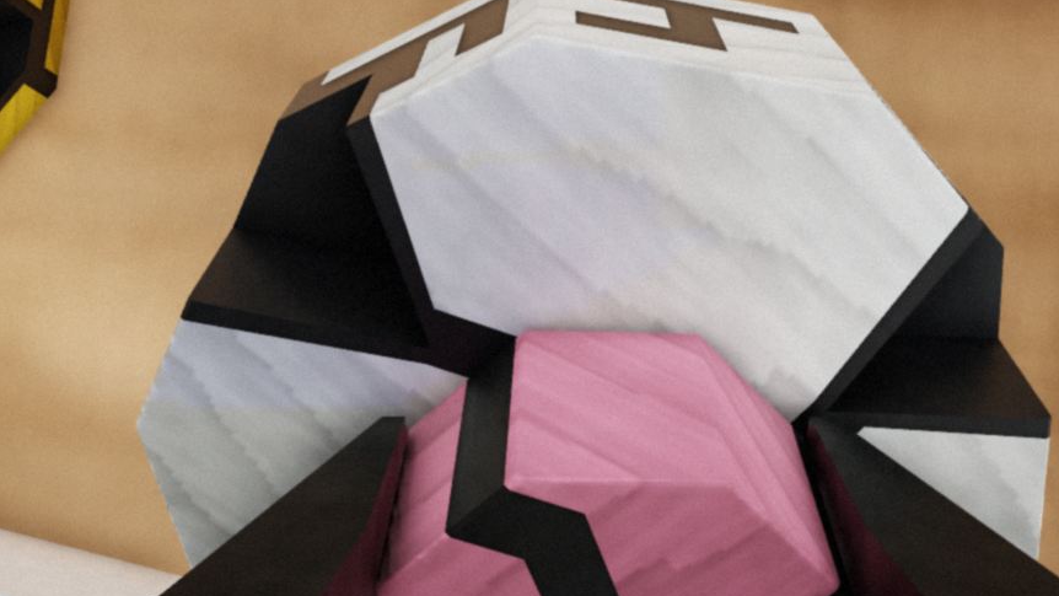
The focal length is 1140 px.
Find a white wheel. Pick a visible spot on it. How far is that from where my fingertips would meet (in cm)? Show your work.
Where the fingertips would meet: pixel (606, 500), depth: about 7.6 cm
White wheel: pixel (621, 327), depth: about 7.1 cm
Forward = object depth - fingertip depth = 7.1 - 7.6 = -0.5 cm
Right of the fingertips: about 0.1 cm
Down from the fingertips: about -1.1 cm
Distance = sqrt(forward^2 + right^2 + down^2) = sqrt((-0.5)^2 + 0.1^2 + (-1.1)^2) = 1.2 cm
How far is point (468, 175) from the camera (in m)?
0.07
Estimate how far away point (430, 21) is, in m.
0.08
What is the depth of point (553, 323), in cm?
7.1
